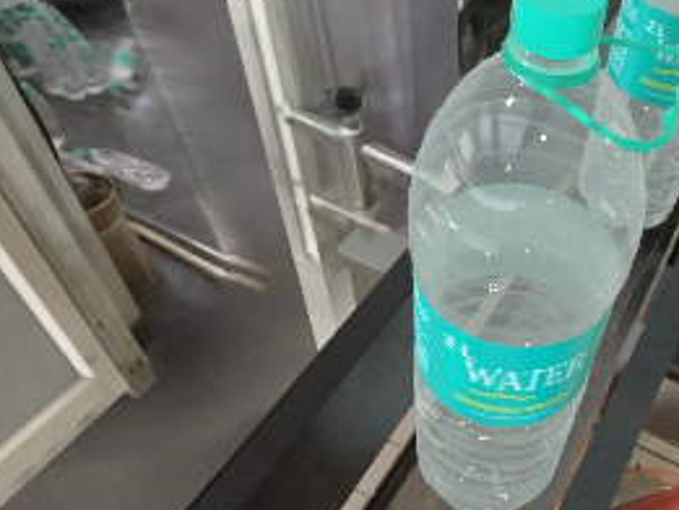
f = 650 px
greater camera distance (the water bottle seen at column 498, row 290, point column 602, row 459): point column 602, row 459
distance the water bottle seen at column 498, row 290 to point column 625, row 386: 114 millimeters
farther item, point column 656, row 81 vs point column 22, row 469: point column 22, row 469
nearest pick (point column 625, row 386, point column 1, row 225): point column 625, row 386
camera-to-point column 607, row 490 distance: 260 millimeters
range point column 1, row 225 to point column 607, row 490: 1133 millimeters
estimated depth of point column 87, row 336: 1433 millimeters
